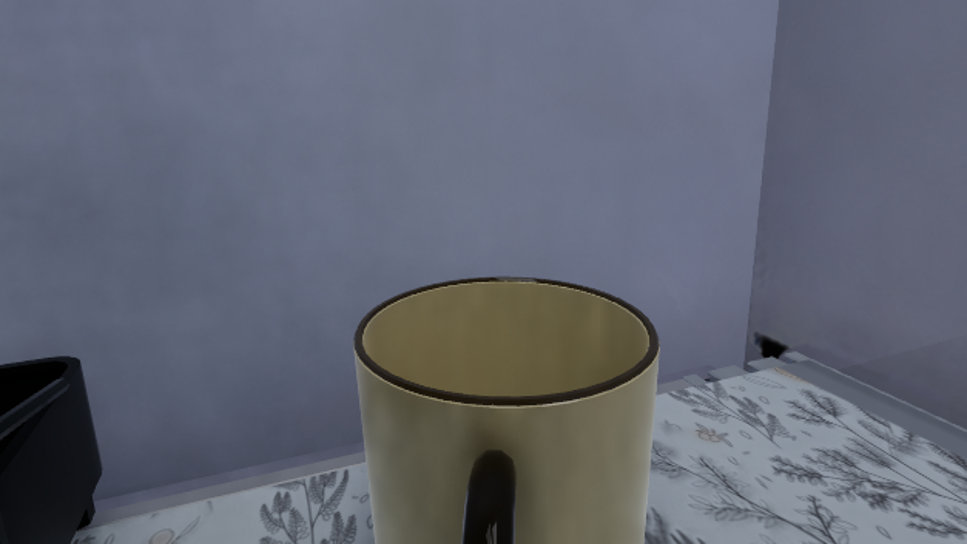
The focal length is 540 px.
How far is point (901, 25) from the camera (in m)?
0.27
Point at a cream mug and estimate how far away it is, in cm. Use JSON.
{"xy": [468, 466], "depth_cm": 11.7}
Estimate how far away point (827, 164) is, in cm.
31.6
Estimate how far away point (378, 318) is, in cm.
16.5
